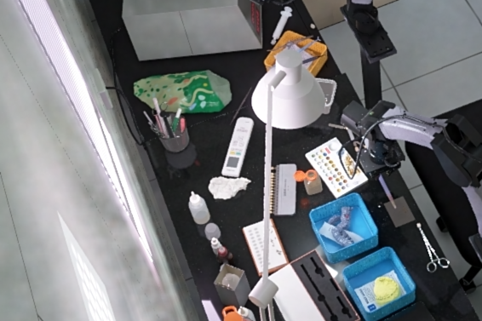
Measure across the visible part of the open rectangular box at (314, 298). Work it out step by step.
Physical span ≈ 15.0 cm
Edge pixels: (283, 317), (338, 285)
Apparent span = √((338 - 283)² + (317 - 285)²) = 64 px
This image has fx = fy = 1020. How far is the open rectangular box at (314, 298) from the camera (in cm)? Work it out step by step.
Depth = focal length · physical span / apparent span = 1020 · 15.0 / 64 = 239.1 cm
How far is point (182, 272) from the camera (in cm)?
333.0
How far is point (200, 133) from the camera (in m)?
2.70
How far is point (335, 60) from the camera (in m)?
3.73
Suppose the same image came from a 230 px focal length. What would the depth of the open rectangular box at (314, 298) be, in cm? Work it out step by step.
Depth = focal length · physical span / apparent span = 230 · 15.0 / 64 = 53.9 cm
